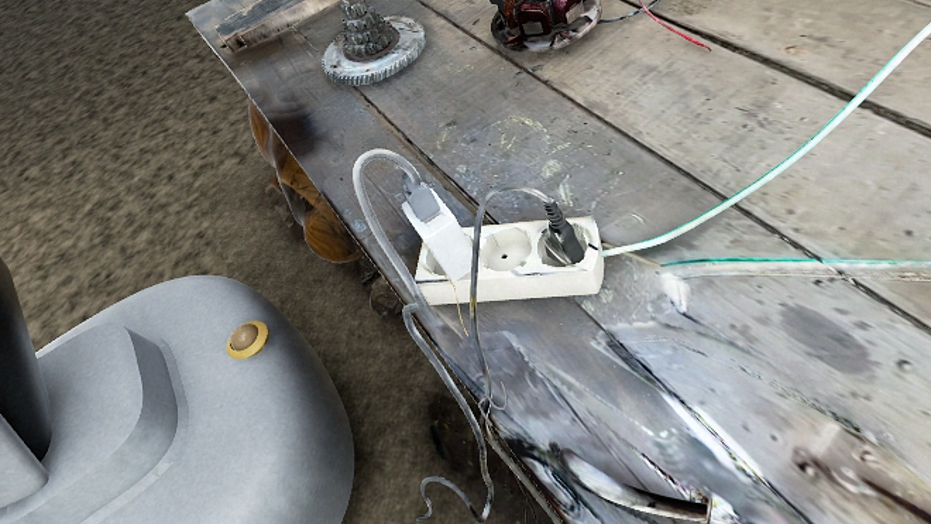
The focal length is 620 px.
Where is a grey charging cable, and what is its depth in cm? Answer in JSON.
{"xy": [437, 365], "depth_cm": 46.7}
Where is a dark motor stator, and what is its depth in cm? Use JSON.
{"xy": [540, 4], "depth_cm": 60.2}
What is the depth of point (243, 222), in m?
1.47
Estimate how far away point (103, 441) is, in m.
0.74
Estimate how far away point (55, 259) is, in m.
1.58
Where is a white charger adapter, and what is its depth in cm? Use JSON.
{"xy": [440, 236], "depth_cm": 39.7}
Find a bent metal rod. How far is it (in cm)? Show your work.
Location: (593, 478)
Edge pixels: (560, 464), (710, 514)
Span in the image = sqrt((710 - 560)^2 + (514 - 464)^2) = 158 px
Physical span: about 8.3 cm
Distance = focal length * physical span / span in the image = 620 * 8.3 / 158 = 32.6 cm
